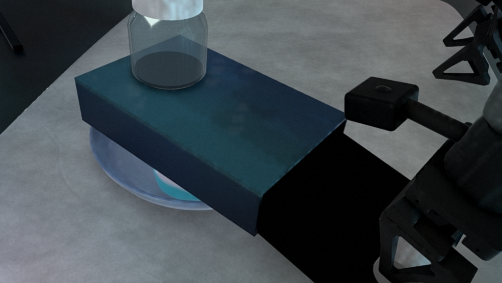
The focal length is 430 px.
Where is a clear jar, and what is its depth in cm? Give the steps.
Position in the image: (172, 42)
Edges: (129, 48), (206, 51)
Apparent size = sqrt((206 - 129)**2 + (51 - 48)**2) = 77 px
True size ~ 7.6 cm
Depth = focal length * true size / apparent size = 430 * 7.6 / 77 = 42.4 cm
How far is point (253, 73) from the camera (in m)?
0.49
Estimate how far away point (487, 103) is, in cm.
26.7
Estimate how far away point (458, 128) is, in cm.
29.1
